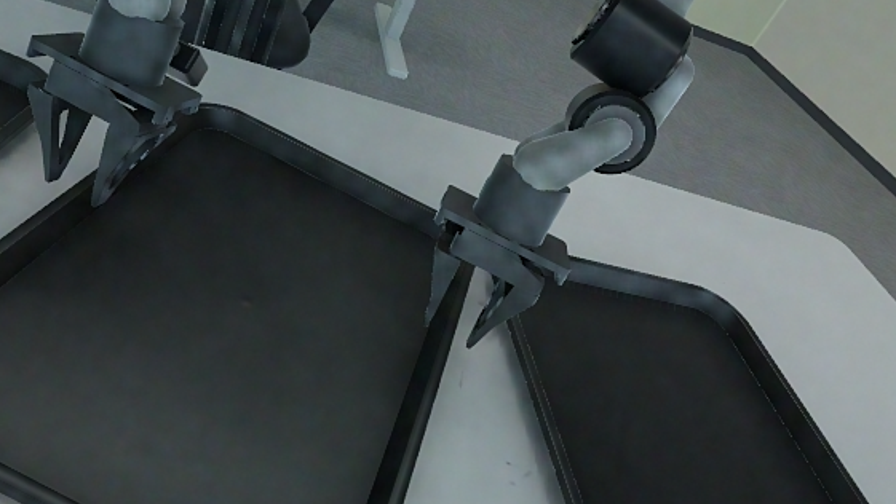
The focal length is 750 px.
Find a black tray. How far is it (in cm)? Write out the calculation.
Position in the image: (176, 385)
Endpoints: (1, 239), (418, 456)
Size in pixels = sqrt((418 - 1)**2 + (456 - 239)**2) = 470 px
Physical size ~ 30.6 cm
Depth = focal length * physical size / size in pixels = 750 * 30.6 / 470 = 48.8 cm
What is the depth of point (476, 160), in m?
0.877
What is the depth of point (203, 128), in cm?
70.5
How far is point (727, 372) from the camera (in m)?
0.727
